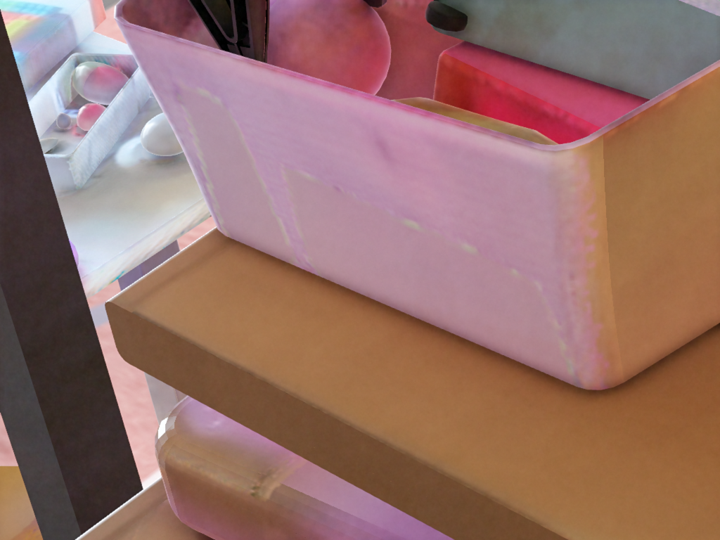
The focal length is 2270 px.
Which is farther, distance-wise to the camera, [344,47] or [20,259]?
[20,259]

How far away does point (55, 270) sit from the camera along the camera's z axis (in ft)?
3.528

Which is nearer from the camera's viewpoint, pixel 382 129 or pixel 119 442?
pixel 382 129

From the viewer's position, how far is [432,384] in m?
0.708

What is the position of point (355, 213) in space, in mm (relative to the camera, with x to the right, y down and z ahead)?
(-1, -18, 722)

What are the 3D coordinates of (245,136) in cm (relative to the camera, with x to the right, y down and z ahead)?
(-3.7, -4.4, 74.2)

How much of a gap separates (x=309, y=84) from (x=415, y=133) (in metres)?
0.045

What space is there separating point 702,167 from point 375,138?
0.099 m

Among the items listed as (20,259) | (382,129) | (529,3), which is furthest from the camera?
(20,259)

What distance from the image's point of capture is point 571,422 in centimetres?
68.1

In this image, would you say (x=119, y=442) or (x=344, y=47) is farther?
(x=119, y=442)

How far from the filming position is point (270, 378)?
2.378 ft

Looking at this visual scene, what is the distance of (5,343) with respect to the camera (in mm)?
1085

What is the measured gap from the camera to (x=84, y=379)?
3.643 feet

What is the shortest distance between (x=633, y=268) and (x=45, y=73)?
0.929 m

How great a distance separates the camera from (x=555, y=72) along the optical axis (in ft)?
2.410

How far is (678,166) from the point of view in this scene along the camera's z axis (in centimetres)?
65.0

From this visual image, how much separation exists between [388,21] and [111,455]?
409 millimetres

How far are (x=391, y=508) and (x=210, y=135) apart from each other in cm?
16.0

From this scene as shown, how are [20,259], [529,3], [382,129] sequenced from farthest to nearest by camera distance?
[20,259]
[529,3]
[382,129]

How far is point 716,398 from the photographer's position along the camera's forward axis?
26.75 inches

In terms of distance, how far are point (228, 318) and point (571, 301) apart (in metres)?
0.140

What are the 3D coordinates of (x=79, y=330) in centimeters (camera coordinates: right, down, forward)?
(-13.6, 2.9, 109.8)
